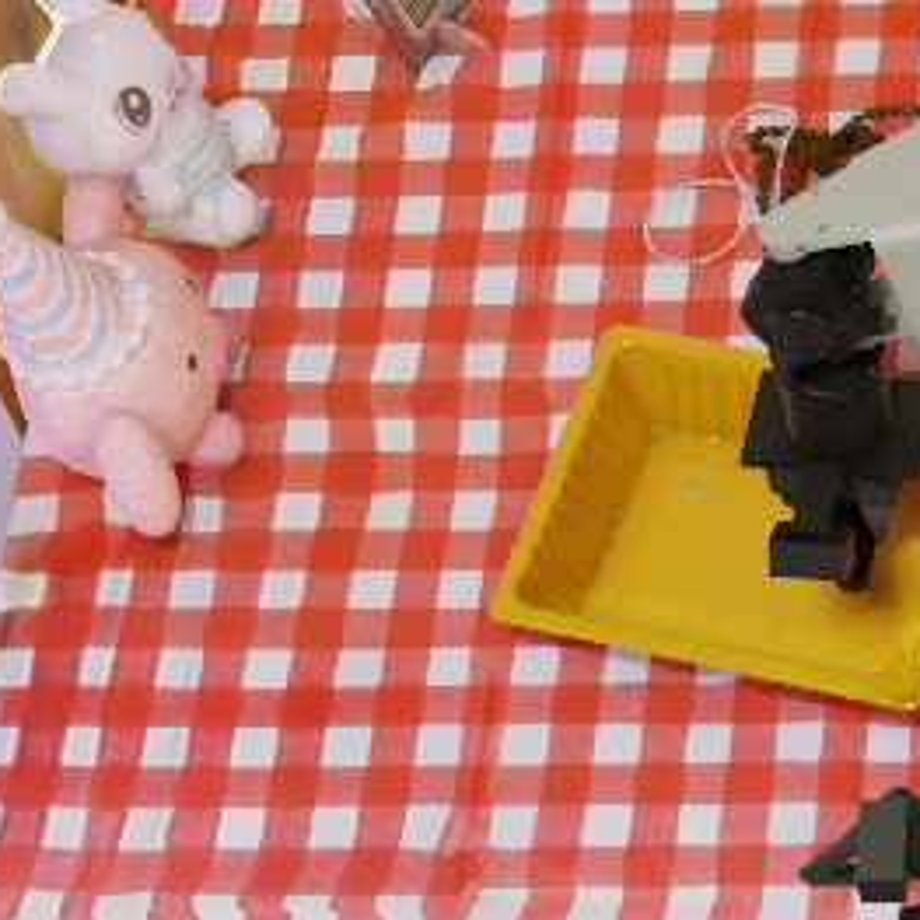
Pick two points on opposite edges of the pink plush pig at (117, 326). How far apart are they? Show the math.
True size: about 12.4 cm
Opposite edges: (21, 403), (188, 270)
Apparent size = sqrt((188 - 21)^2 + (403 - 270)^2) = 213 px
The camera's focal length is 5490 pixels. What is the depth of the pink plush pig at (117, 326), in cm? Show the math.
Distance = focal length * true size / apparent size = 5490 * 12.4 / 213 = 319.6 cm
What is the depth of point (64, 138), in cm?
319.1
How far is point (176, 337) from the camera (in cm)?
314.1
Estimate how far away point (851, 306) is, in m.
2.882
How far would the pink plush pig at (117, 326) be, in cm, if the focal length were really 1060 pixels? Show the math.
Distance = focal length * true size / apparent size = 1060 * 12.4 / 213 = 61.7 cm
